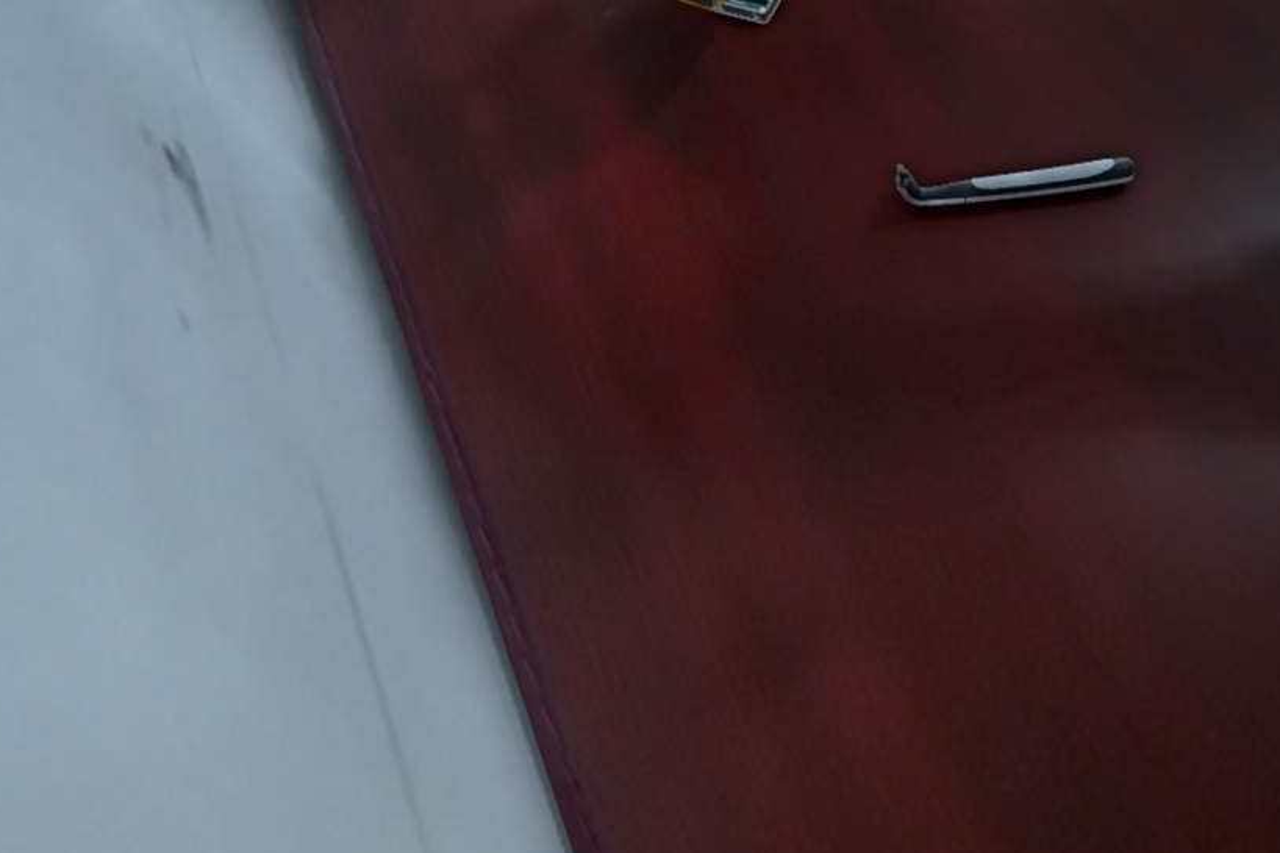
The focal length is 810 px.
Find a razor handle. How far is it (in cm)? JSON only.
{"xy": [1047, 185], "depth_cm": 43.1}
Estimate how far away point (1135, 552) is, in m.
0.386
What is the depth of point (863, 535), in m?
0.425
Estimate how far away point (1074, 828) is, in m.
0.365
